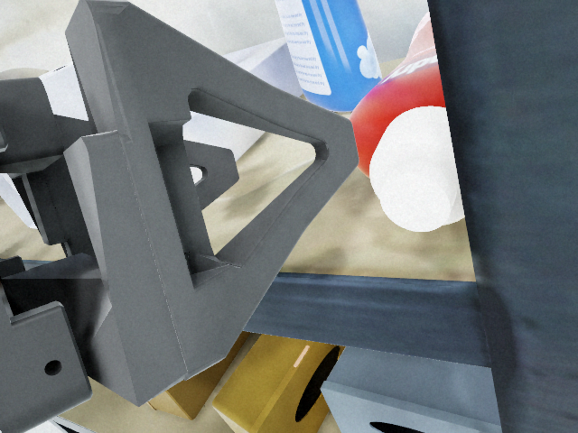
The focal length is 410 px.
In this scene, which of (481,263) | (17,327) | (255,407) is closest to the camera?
(17,327)

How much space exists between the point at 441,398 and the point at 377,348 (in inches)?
11.17

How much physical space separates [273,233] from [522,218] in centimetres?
7.9

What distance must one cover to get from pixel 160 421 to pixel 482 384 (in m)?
0.499

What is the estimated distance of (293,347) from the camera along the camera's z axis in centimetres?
54.9

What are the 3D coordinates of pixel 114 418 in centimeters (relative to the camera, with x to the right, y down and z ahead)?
(-30.0, 34.6, 70.6)

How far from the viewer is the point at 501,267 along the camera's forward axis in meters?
0.138

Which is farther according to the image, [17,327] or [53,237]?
[53,237]

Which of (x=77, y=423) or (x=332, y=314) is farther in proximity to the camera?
(x=77, y=423)

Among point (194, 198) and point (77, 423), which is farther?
point (77, 423)

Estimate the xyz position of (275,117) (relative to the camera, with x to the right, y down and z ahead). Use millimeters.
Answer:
(-3, -24, 99)

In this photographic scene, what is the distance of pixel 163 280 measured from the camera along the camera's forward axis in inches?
2.73

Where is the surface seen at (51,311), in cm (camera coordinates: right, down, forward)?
(-3.9, 1.6, 6.7)

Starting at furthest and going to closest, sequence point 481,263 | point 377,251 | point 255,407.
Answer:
point 255,407 → point 377,251 → point 481,263

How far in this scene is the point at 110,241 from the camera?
0.065 metres

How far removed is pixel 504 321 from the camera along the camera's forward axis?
0.153 m

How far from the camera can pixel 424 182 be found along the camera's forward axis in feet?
0.480

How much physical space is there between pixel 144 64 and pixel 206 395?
2.225 ft

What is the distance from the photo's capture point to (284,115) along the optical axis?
103 mm

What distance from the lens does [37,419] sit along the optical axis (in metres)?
0.067

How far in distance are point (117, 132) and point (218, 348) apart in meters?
0.042

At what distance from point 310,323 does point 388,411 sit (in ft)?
0.980

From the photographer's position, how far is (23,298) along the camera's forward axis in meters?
0.101
